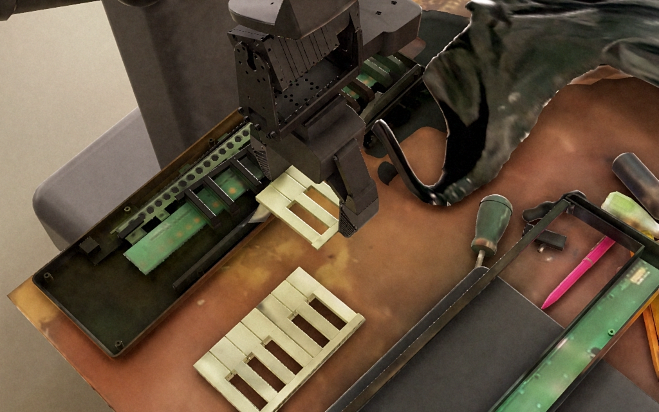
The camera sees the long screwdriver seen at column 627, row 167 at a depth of 82.2 centimeters.
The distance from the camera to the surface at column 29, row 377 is 154.3 centimeters.
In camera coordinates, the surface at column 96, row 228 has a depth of 81.8 centimeters.
